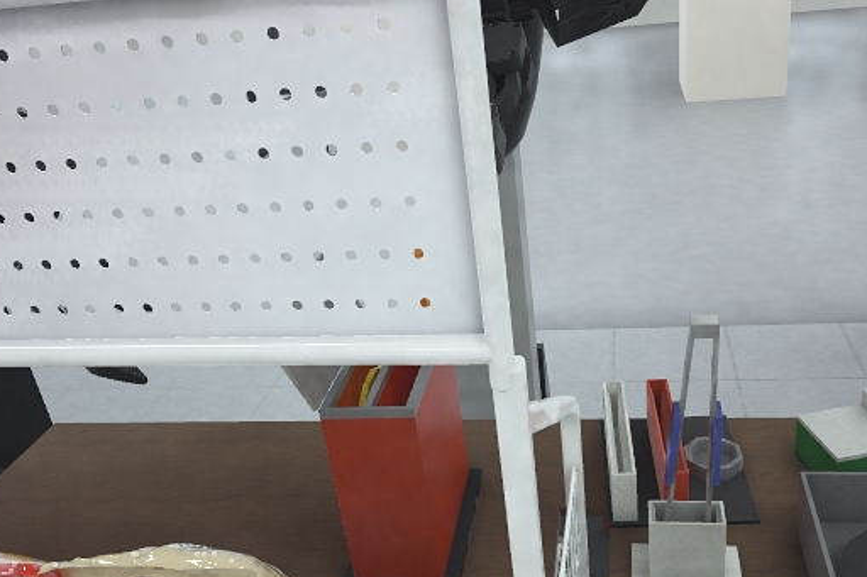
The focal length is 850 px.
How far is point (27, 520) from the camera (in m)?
0.88
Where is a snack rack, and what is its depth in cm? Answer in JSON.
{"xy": [446, 330], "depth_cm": 41.5}
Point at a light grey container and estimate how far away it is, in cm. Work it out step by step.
Pixel: (688, 562)
Endpoints: (631, 555), (738, 555)
Apparent span = 738 - 631 = 107 px
Actual span ≈ 9.0 cm
Distance = focal length * actual span / apparent span = 850 * 9.0 / 107 = 71.5 cm
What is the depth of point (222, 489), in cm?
89.9
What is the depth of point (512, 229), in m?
1.33
